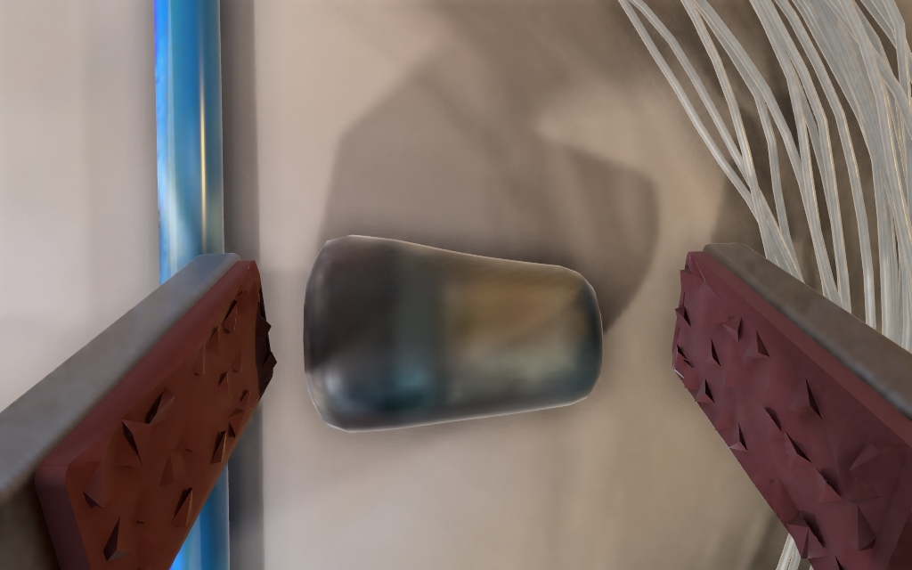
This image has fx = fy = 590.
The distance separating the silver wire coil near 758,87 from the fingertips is two inches.
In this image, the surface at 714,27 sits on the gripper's right.
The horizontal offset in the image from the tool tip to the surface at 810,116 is two inches to the right.
